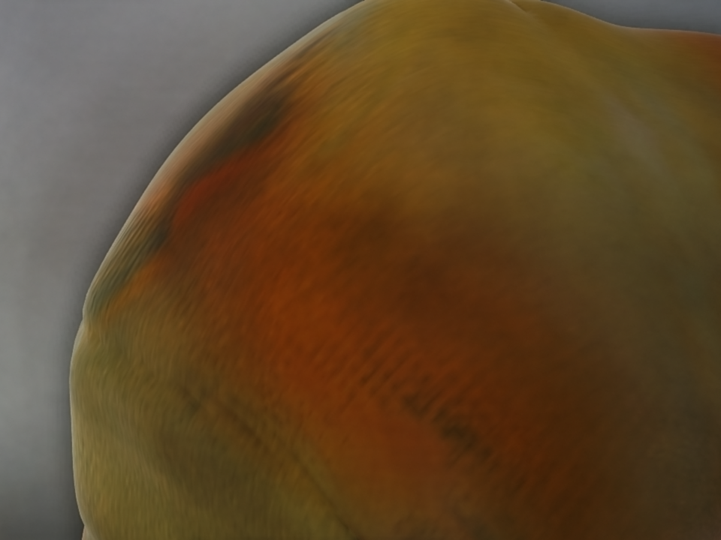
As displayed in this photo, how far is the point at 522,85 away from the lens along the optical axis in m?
0.072

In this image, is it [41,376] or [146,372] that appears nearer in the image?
[146,372]

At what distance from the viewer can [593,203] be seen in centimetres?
6.8

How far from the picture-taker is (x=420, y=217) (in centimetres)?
6.4

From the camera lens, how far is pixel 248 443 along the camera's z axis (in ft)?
0.225

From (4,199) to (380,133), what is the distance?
5.2 cm

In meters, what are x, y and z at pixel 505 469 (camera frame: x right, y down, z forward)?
(0.009, 0.013, 0.063)

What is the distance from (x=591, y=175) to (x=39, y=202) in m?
0.061

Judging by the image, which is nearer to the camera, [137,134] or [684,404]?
[684,404]

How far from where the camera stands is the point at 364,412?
6.3 cm

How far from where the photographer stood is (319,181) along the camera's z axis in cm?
6.7

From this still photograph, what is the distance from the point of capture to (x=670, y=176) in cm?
7.4

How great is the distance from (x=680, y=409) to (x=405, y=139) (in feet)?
0.086

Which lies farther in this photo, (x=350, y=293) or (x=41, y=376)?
(x=41, y=376)

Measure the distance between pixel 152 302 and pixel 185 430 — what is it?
0.010 metres

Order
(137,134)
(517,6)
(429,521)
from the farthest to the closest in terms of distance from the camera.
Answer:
(137,134) > (517,6) > (429,521)

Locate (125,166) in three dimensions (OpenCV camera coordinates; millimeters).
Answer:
(-25, -11, 104)

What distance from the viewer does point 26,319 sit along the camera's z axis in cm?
10.5

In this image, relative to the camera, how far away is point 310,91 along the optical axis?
74 millimetres

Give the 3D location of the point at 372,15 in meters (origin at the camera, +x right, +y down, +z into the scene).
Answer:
(0.001, -0.021, 0.080)

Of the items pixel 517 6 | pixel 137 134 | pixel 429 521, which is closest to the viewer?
pixel 429 521
